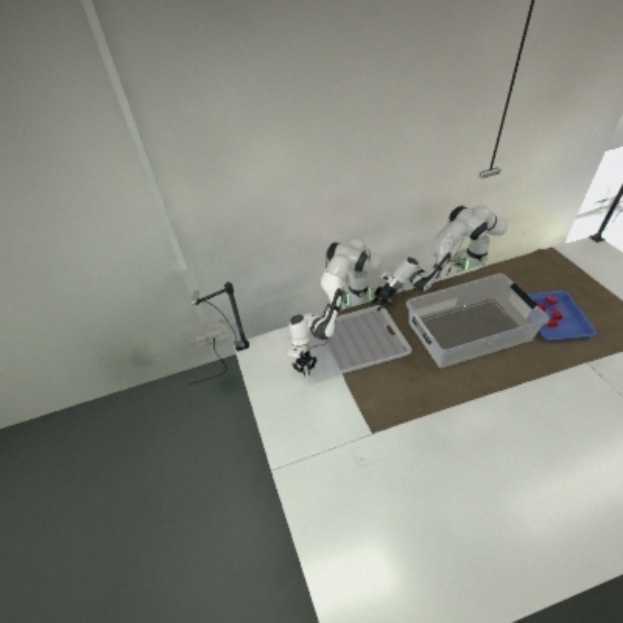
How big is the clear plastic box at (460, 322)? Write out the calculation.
Real span ≈ 61.8 cm
Edge pixels: (417, 335), (534, 302)
Apparent span = √((534 - 417)² + (335 - 302)²) = 122 px
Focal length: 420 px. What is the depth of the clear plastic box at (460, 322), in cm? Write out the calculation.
Distance from the camera = focal length · real span / apparent span = 420 · 61.8 / 122 = 212.8 cm
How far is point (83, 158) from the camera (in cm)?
204.9
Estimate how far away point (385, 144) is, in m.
2.489
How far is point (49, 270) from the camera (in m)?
2.389
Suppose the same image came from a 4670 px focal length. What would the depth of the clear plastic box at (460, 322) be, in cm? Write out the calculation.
Distance from the camera = focal length · real span / apparent span = 4670 · 61.8 / 122 = 2365.6 cm
